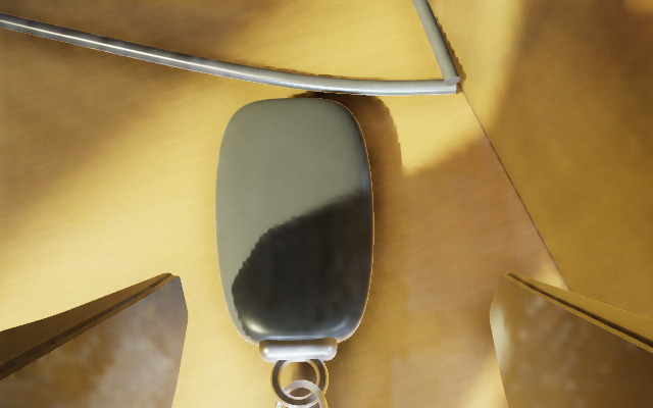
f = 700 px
Estimate the camera's range to the thin cord at <279, 81>. (in centimetres) Answer in JSON.

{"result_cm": 16}

Which is farther out, the spot at pixel <556, 308> or the key fob at <307, 266>? Answer in JSON.

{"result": "key fob at <307, 266>"}

what is distance between the spot at pixel <402, 250> and the thin cord at <279, 81>
(in centimetres) Answer in JSON.

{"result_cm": 5}

How far is the spot at pixel <140, 179> away from the spot at pixel <556, 308>? (in centimetres) Answer in JSON.

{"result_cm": 10}

Work out how far the spot at pixel <428, 308> is from the camera's viewpoint. (in centimetres) Answer in JSON.

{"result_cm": 15}

How far is the spot at pixel <428, 308> located from the key fob at <307, 266>? (in centimetres) Answer in JSON.

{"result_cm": 3}

Checking: how far is the spot at pixel <232, 120> from my camera right now? (in centimetres) Answer in JSON.

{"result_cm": 15}

